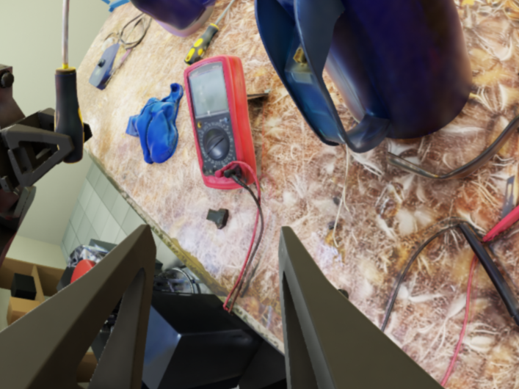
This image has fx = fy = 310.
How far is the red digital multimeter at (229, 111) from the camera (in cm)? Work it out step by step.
Actual span ≈ 16.8 cm
Edge pixels: (219, 54), (244, 187)
Span in the image = √((244 - 219)² + (187 - 54)²) = 135 px
Depth = focal length · actual span / span in the image = 310 · 16.8 / 135 = 38.6 cm
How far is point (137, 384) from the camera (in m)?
0.080
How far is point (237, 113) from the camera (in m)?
0.375
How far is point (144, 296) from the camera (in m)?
0.092
